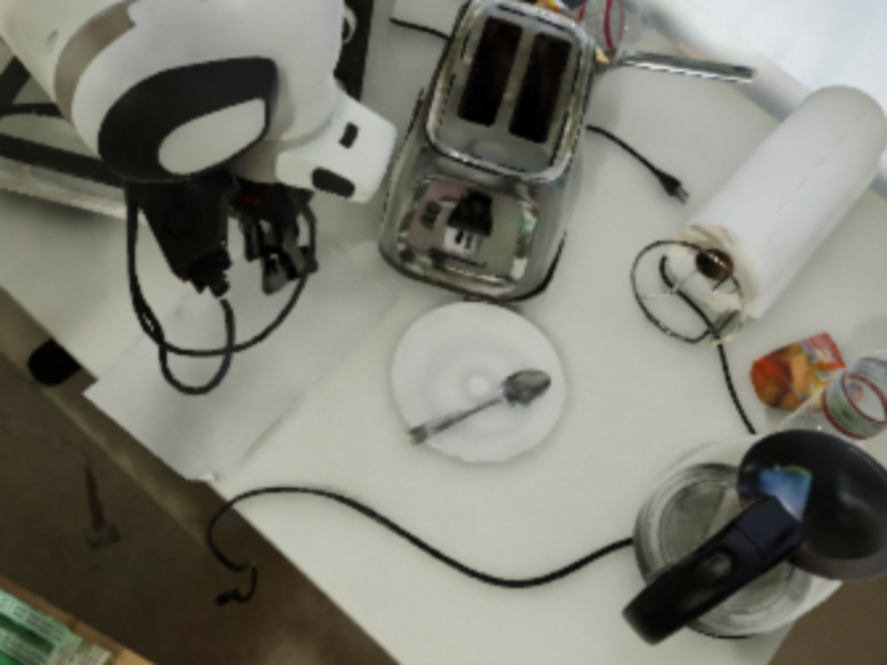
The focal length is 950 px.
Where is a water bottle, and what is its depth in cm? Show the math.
Location: (853, 411)
Edges: (831, 381), (876, 435)
Apparent size = sqrt((876 - 831)^2 + (435 - 381)^2) = 70 px
Physical size ≈ 6.1 cm
Depth = focal length * physical size / apparent size = 950 * 6.1 / 70 = 82.8 cm
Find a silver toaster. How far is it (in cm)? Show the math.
Location: (485, 205)
Edges: (452, 291), (541, 8)
Apparent size = sqrt((541 - 452)^2 + (291 - 8)^2) = 297 px
Physical size ≈ 28.8 cm
Depth = focal length * physical size / apparent size = 950 * 28.8 / 297 = 92.1 cm
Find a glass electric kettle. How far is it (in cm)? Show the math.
Location: (811, 525)
Edges: (646, 585), (883, 467)
Apparent size = sqrt((883 - 646)^2 + (585 - 467)^2) = 265 px
Physical size ≈ 20.5 cm
Depth = focal length * physical size / apparent size = 950 * 20.5 / 265 = 73.5 cm
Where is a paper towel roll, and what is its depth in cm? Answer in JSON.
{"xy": [747, 234], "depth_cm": 94.0}
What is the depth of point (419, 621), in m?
0.82
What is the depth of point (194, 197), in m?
0.64
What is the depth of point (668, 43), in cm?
119.9
